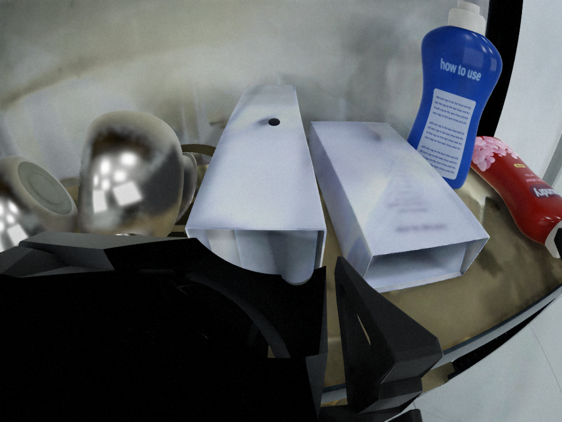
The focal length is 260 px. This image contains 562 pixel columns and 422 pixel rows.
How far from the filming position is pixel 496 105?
0.32m

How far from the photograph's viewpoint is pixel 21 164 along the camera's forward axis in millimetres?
150

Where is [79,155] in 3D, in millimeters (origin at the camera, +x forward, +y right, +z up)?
(341, -333, 92)

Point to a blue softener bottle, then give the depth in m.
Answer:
[467,73], 0.204 m

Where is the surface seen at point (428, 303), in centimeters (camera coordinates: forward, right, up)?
(18.1, 11.9, -7.4)

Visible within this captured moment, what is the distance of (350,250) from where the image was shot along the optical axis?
0.649 feet

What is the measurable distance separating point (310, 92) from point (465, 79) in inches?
8.40

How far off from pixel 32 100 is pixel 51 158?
11.0 centimetres

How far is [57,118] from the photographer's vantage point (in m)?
0.29

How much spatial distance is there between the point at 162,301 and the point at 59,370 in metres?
0.01

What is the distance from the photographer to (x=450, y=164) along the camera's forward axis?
0.900ft

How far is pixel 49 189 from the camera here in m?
0.18

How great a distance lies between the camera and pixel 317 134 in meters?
0.29

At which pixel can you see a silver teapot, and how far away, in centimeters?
(150, 156), 16.5 centimeters

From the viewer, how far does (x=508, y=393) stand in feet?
1.50

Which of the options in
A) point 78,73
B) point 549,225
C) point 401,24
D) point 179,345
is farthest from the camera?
point 401,24

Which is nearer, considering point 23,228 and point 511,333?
point 23,228

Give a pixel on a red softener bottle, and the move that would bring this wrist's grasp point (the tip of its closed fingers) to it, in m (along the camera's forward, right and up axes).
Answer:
(523, 186), offset (0.081, 0.305, 0.059)

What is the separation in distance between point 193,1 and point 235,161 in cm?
27.8

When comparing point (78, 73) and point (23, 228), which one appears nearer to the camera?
point (23, 228)
